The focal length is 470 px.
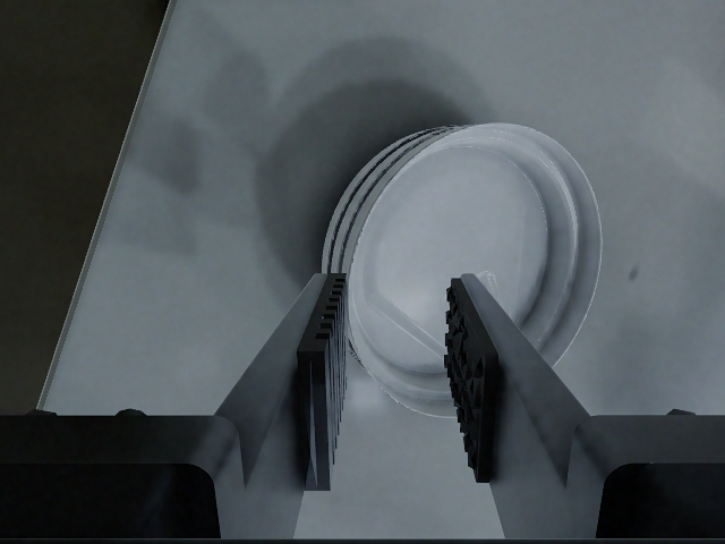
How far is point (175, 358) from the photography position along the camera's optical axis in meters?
0.15

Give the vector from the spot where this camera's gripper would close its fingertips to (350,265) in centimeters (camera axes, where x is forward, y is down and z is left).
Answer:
(1.8, -1.3, 1.0)

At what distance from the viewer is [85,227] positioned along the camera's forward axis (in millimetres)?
1055

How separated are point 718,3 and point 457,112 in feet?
0.47

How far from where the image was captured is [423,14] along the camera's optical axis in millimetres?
153

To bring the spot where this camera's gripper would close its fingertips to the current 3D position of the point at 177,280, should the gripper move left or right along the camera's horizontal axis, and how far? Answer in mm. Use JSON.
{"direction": "left", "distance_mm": 63}

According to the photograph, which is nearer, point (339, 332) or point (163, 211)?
point (339, 332)

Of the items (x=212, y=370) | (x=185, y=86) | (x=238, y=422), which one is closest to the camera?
(x=238, y=422)

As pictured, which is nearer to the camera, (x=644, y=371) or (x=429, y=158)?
(x=429, y=158)

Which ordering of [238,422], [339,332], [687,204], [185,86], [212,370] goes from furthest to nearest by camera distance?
[687,204], [212,370], [185,86], [339,332], [238,422]

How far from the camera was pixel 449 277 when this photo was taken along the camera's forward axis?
6.21 inches

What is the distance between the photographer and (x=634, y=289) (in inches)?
8.87

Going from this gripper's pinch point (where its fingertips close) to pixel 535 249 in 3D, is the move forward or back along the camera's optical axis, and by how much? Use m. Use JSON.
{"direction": "forward", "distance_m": 0.064}

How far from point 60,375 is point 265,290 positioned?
6.2 centimetres

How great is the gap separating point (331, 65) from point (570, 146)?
10.5 cm

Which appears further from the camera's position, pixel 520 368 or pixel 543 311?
pixel 543 311

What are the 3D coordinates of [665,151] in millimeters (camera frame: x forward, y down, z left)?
(210, -56, -140)

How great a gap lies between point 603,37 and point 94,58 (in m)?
1.08

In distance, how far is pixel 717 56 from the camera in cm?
20.7

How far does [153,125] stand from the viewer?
0.436ft

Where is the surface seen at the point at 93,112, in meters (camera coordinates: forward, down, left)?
(1.009, -0.330, 0.556)

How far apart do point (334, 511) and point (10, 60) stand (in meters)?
1.12

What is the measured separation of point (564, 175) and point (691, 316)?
0.521 ft

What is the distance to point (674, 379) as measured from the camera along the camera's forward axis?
0.843 ft

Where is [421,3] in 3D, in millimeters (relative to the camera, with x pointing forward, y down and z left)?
(152, -87, -19)

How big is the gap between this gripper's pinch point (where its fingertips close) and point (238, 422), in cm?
5.9

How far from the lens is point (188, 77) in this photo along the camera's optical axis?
0.437ft
